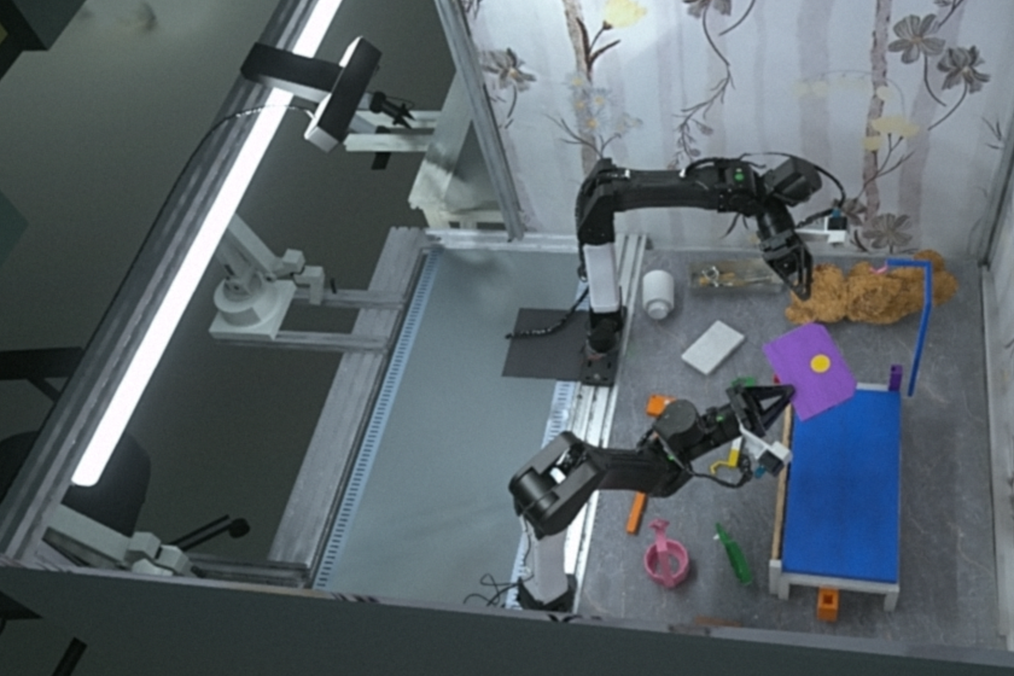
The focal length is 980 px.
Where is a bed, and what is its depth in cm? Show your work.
Location: (849, 495)
Endpoints: (783, 429), (901, 443)
Size in pixels = √((901 − 783)² + (443 − 429)²) = 119 px
True size ≈ 20.5 cm
Depth = focal length × true size ÷ size in pixels = 980 × 20.5 ÷ 119 = 168.8 cm
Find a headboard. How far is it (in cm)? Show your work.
Location: (811, 355)
Endpoints: (783, 385), (839, 354)
Size in pixels = √((839 − 783)² + (385 − 354)²) = 64 px
True size ≈ 10.3 cm
Depth = focal length × true size ÷ size in pixels = 980 × 10.3 ÷ 64 = 157.7 cm
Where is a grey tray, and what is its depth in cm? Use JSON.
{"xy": [742, 268], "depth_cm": 211.4}
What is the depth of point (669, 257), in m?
2.17
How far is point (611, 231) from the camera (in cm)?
170.2
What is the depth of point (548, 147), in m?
2.05
